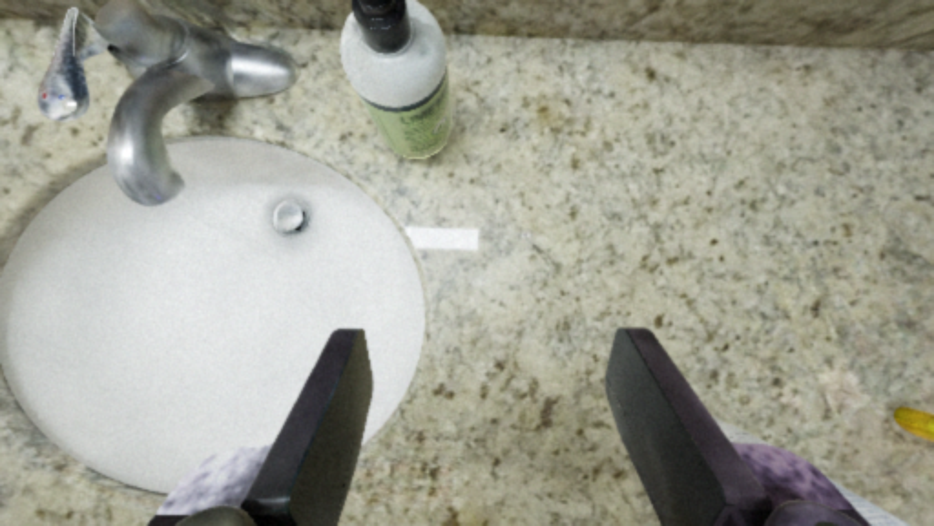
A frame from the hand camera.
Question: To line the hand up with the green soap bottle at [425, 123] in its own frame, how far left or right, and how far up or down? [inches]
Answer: Aligning the claw with the green soap bottle at [425, 123] in the gripper's frame takes 1.4 in left and 1.2 in up.

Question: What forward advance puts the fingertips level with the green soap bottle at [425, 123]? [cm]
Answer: It's 20.4 cm.

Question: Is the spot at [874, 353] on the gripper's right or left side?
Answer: Confirmed: right.

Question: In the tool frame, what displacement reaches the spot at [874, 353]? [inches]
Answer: Using the gripper's own axes, the move from the fingertips to the spot at [874, 353] is 14.9 in right, 6.6 in down and 6.8 in forward.

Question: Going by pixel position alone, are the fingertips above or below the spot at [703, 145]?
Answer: In the image, the fingertips are below the spot at [703, 145].

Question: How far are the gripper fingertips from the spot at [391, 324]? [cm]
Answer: The gap is 36.2 cm.

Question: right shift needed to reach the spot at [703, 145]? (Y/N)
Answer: Y

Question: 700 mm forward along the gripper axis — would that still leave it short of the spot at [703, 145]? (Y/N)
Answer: N

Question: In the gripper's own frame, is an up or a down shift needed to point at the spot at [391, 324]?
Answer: In the gripper's own frame, the vertical direction toward the spot at [391, 324] is down.

